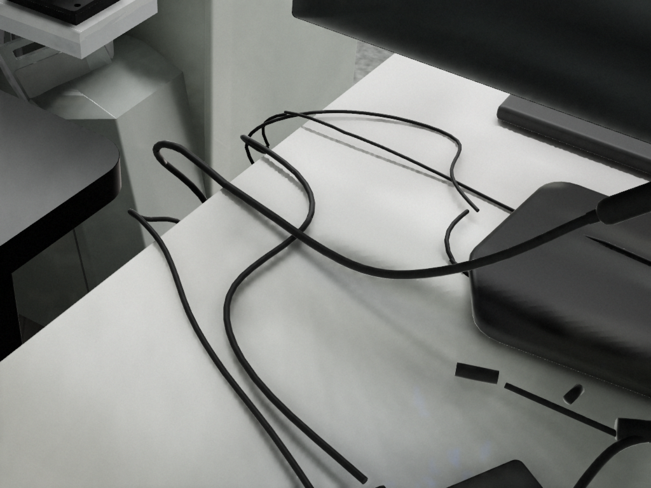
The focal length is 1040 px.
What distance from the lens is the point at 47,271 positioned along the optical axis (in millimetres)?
1250

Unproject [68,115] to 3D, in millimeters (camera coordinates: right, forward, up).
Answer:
(-272, 1093, 136)

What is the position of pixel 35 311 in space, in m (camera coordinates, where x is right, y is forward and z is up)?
(-0.367, 1.311, -0.085)

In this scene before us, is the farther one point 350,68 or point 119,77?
point 350,68

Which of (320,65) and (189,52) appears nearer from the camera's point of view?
(189,52)

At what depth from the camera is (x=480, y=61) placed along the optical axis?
1.862ft

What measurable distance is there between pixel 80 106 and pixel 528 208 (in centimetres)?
59.3

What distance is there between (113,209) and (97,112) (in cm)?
11.8

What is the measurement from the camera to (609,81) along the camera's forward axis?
528 mm

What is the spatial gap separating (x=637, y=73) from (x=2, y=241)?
0.372m

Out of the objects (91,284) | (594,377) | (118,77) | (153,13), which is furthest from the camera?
(91,284)

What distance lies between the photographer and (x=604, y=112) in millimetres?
548

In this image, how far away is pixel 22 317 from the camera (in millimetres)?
1345

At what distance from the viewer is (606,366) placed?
0.562 metres

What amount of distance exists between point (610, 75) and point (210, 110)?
731mm

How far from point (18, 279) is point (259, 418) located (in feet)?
2.790

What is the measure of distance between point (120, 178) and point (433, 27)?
0.252m

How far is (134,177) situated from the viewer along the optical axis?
1148mm

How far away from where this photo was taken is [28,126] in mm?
712

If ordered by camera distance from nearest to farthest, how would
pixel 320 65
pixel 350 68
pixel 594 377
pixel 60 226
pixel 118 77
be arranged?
pixel 594 377, pixel 60 226, pixel 118 77, pixel 320 65, pixel 350 68

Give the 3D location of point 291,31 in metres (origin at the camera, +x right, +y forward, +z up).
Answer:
(-0.043, 1.304, 0.268)

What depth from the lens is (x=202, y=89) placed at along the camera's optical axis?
1.183 m

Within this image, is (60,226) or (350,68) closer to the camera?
(60,226)
